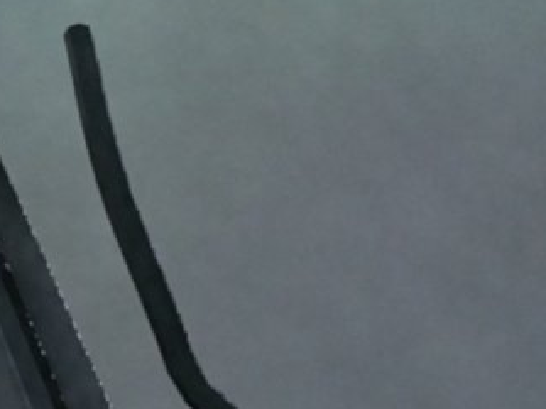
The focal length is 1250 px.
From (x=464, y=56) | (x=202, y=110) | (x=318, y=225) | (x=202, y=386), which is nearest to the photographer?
(x=202, y=386)

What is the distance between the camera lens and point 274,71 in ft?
5.343

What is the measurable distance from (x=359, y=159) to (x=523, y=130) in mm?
232

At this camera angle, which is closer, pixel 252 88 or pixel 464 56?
pixel 252 88

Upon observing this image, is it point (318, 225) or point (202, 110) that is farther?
point (202, 110)

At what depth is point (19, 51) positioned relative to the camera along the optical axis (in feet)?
5.194

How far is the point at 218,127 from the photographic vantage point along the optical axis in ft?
5.037

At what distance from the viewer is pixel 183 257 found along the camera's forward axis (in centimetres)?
137.5

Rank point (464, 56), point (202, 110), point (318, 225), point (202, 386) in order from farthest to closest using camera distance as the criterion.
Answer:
point (464, 56) → point (202, 110) → point (318, 225) → point (202, 386)

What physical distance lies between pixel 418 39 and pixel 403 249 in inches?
15.85

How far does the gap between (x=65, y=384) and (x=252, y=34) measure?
1.489 meters

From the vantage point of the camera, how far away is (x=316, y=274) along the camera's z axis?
4.550 feet

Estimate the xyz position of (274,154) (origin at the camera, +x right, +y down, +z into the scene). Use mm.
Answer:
(2, -60, 1515)

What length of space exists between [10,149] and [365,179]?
0.422 m

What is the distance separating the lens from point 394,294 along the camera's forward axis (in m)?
1.383

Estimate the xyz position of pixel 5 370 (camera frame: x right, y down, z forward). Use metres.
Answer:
(-0.045, 0.028, 0.212)

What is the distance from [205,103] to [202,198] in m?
0.169

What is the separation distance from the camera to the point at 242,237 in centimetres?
141.0

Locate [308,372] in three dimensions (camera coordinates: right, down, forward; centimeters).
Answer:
(3.6, 17.0, 129.0)

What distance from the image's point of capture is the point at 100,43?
5.312 feet

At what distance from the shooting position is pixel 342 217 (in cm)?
145.6

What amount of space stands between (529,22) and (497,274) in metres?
0.504
